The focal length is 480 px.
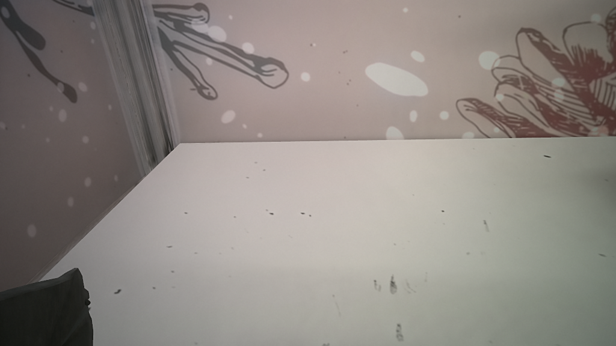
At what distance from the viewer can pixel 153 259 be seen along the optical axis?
32.8cm

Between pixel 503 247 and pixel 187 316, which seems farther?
pixel 503 247

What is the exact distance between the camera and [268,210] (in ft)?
1.216

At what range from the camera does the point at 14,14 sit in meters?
0.380

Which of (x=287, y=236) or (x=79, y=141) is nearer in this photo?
(x=287, y=236)

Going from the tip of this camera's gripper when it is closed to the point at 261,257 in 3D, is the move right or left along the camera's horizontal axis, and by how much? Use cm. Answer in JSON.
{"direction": "left", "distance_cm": 4.0}

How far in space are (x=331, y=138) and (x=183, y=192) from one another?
0.598 feet

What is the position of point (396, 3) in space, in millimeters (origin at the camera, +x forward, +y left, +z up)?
(456, -84, 163)

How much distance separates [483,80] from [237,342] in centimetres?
35.3

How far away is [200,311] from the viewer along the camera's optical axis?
278 millimetres

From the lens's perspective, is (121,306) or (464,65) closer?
(121,306)

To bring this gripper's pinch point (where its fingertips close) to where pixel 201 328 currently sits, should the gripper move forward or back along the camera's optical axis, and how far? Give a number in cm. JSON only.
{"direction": "forward", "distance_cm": 18.2}

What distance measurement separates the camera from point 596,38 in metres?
0.438

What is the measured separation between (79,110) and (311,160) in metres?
0.225

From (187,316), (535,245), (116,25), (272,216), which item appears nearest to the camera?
(187,316)

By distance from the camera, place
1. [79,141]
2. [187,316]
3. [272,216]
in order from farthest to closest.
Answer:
1. [79,141]
2. [272,216]
3. [187,316]

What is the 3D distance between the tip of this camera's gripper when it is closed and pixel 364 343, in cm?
17.5

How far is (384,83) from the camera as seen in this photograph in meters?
0.490

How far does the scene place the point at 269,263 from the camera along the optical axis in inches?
12.26

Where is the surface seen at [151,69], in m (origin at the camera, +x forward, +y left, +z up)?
(0.514, 0.168, 0.111)

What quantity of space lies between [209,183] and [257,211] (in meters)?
0.072

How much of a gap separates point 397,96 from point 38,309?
0.459m

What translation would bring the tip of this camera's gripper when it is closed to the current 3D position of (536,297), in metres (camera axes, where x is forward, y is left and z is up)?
(0.178, -0.116, -0.044)

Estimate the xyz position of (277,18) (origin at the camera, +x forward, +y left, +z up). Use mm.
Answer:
(483, 31, 156)

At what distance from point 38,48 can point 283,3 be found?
0.225 m

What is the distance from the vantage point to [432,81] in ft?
1.576

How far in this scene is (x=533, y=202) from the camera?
1.131 feet
